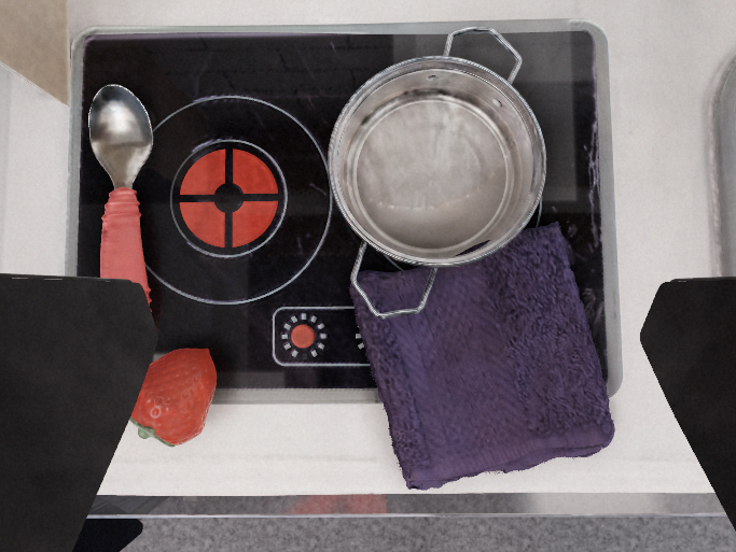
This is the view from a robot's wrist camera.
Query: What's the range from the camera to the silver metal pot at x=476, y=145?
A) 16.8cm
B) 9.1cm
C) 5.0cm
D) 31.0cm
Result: D
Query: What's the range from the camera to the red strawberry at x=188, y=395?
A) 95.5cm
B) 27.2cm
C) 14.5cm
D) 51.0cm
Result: B
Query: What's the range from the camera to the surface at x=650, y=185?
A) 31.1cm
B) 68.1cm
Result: A
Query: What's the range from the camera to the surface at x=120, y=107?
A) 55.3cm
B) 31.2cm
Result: B
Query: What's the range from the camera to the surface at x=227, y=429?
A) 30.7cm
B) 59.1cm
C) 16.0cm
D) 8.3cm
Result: A
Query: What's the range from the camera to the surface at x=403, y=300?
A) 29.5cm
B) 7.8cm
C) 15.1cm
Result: A
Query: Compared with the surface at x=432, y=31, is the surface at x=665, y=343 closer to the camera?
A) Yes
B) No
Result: A
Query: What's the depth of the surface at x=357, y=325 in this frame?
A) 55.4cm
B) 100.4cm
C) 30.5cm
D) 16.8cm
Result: C
